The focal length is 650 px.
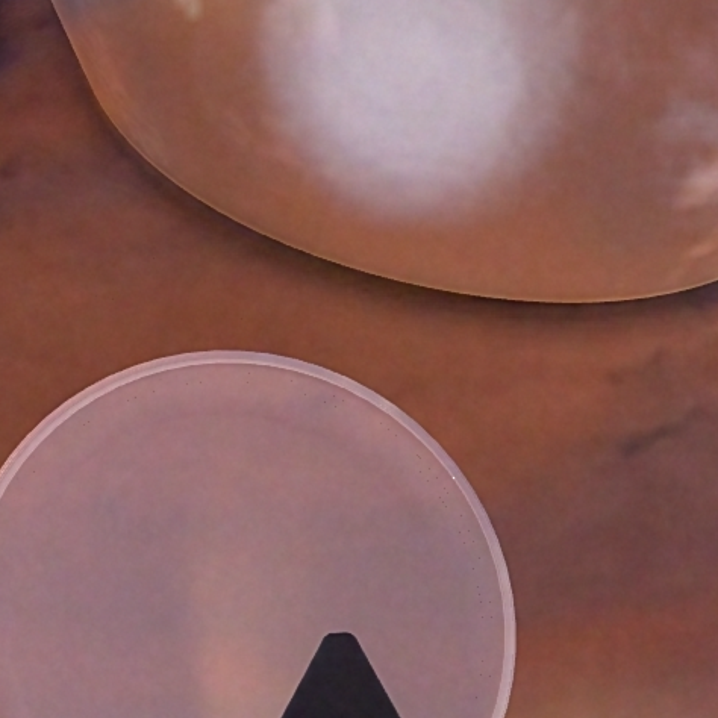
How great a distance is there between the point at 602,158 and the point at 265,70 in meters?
0.06

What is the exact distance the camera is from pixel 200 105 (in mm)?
130

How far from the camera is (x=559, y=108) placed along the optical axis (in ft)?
0.32

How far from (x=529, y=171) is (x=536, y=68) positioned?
27mm

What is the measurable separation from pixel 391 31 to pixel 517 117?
26 mm

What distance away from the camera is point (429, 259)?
15.6 centimetres

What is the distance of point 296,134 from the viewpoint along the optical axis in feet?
0.41

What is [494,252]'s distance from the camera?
0.482 feet

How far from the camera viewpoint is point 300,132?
0.12m

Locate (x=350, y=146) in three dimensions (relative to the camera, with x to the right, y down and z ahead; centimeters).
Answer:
(-0.2, -4.2, 12.3)

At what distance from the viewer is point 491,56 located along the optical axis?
0.09 metres

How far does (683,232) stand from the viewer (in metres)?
0.13

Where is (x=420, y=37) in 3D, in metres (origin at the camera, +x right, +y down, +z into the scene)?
(0.010, -0.050, 0.091)

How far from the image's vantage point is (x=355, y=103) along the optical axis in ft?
0.36

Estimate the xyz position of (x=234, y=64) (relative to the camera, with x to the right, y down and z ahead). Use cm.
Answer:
(-2.3, -5.6, 11.2)
